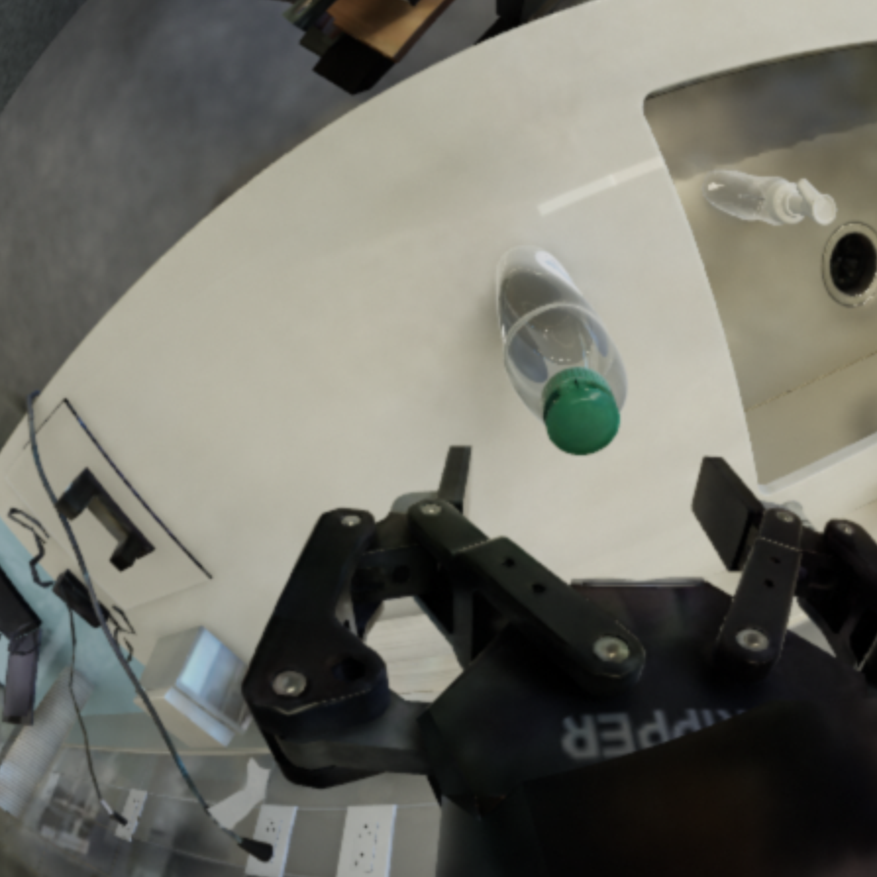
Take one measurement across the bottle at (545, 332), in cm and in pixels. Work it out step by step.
True span: about 4.7 cm
Edges: (502, 340), (604, 322)
Span in the image = sqrt((604 - 502)^2 + (340 - 322)^2) = 104 px
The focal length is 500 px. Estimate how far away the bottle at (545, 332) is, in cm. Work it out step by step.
Distance from the camera = focal length * true span / span in the image = 500 * 4.7 / 104 = 22.6 cm
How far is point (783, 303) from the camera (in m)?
0.529
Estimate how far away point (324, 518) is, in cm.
10.8
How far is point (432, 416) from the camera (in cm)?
43.7
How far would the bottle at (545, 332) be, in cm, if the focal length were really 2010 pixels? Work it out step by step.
Distance from the camera = focal length * true span / span in the image = 2010 * 4.7 / 104 = 90.8 cm
